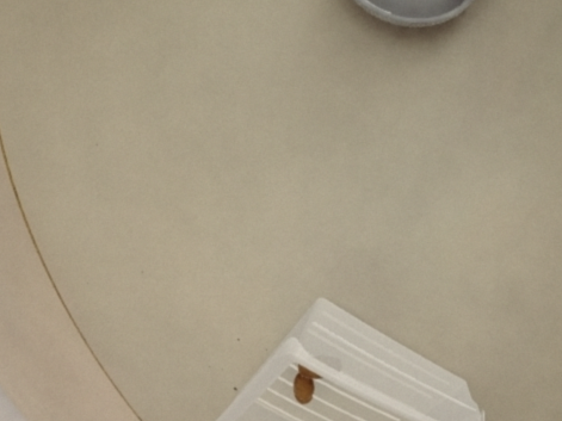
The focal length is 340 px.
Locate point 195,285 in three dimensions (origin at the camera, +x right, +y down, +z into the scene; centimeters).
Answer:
(-4.2, 3.6, 15.7)

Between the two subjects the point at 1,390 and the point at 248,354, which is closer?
the point at 248,354

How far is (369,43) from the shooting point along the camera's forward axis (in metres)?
0.10

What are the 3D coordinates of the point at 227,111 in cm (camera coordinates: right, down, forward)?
(-2.1, -3.8, 12.6)

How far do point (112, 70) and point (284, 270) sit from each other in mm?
121

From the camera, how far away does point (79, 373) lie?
0.23 meters

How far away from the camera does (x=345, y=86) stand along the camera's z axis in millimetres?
111

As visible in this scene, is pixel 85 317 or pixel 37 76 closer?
pixel 37 76

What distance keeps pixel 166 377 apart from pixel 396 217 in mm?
173

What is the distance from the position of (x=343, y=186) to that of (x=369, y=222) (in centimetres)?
1.7

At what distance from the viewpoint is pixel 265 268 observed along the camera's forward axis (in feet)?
0.47

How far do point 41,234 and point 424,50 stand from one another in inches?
9.27

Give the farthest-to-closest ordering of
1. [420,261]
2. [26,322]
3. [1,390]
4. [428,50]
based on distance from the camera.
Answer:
[1,390]
[26,322]
[420,261]
[428,50]

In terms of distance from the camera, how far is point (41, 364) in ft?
0.83

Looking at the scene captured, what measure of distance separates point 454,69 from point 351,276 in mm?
89

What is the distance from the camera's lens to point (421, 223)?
118mm

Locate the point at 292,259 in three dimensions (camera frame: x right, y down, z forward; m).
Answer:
(0.005, 0.020, 0.138)

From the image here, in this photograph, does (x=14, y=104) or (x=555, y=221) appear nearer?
(x=555, y=221)

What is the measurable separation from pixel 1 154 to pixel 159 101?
14.8 cm

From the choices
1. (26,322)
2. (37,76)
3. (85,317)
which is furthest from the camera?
(26,322)

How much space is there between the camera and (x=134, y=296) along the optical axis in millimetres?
172

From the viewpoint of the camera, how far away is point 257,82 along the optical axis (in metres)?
0.12

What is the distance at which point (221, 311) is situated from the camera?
0.516ft
